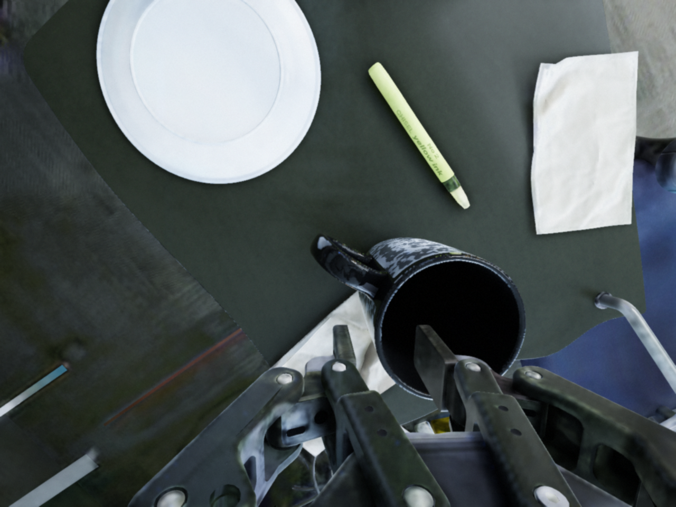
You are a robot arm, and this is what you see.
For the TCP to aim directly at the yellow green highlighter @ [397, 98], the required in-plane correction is 4.4 cm right and 15.0 cm up.
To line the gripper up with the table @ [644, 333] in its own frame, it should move 28.2 cm right and 6.5 cm down.
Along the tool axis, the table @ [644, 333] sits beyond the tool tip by 13.2 cm.
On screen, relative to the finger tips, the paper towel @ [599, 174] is higher.
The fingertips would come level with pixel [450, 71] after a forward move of 18.2 cm.
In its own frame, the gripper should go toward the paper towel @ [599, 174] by 25.4 cm right and 8.6 cm up.
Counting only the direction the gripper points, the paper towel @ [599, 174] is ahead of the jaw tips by 17.8 cm.
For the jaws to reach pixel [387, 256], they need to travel 1.8 cm right, 2.7 cm up and 7.0 cm forward.
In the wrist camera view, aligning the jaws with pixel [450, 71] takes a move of 9.6 cm right and 17.8 cm up.
